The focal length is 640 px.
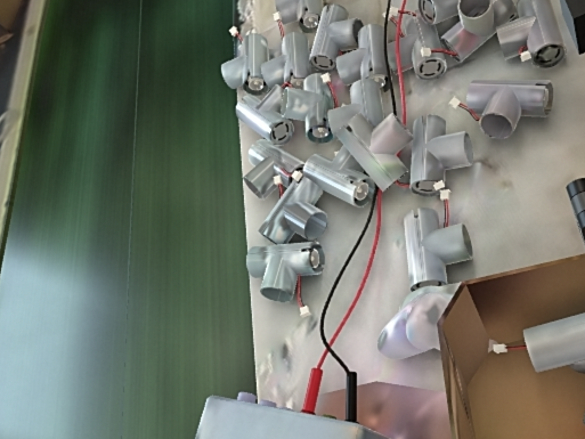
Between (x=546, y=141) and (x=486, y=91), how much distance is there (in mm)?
73

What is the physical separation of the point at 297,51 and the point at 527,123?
28.9 cm

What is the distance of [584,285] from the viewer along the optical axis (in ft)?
1.489

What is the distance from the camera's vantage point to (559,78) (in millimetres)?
596

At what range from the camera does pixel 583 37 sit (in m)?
0.274

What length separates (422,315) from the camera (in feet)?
1.664

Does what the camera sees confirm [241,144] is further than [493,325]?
Yes

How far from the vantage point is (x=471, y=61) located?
25.94 inches

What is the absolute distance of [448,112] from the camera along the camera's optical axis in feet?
2.112

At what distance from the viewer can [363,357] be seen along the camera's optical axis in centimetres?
56.7

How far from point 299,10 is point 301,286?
0.350m

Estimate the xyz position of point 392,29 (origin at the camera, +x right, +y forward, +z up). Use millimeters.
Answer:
(117, 737, 217)

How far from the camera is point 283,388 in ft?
1.950

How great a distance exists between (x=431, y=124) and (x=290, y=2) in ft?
0.949

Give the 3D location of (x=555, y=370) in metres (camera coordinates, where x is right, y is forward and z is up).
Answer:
(0.206, 0.474, -0.117)

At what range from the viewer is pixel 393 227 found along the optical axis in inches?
24.17

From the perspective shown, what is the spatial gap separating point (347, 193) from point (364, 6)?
278 mm

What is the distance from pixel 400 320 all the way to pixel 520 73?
28.6 centimetres

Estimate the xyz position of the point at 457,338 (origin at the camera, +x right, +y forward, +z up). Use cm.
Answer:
(12.7, 47.3, -9.1)
